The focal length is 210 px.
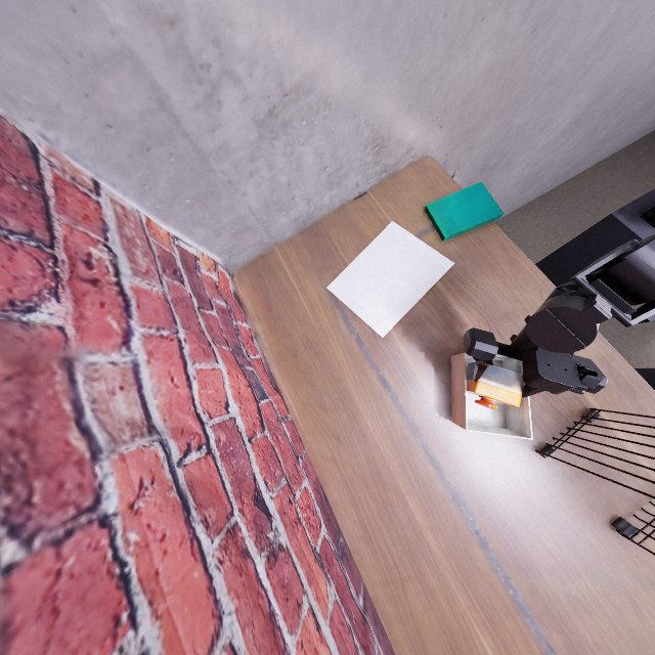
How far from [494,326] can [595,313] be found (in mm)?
330

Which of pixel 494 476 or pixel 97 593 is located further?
pixel 494 476

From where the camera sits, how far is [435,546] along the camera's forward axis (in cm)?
46.0

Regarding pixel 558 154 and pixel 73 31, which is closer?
pixel 73 31

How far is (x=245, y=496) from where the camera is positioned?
0.324 m

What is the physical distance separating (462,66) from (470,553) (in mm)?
1075

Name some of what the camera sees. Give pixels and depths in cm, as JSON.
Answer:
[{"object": "white rectangular sheet", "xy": [401, 256], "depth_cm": 60.9}, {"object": "black wire file holder", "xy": [592, 416], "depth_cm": 44.5}]

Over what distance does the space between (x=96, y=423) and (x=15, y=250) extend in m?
0.193

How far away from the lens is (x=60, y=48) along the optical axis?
26.1 cm

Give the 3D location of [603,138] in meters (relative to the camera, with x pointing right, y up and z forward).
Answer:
(1.476, 1.011, 1.149)

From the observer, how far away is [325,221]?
2.243 ft

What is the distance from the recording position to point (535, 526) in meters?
0.437

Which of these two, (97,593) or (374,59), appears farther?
(374,59)

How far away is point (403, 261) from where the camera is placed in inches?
23.81

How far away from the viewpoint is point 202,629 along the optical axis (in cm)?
18.8

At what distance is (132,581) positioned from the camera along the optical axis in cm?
17.1

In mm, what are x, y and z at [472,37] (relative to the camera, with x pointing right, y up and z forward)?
(307, 616, 455)

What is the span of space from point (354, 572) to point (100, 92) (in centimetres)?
95.8
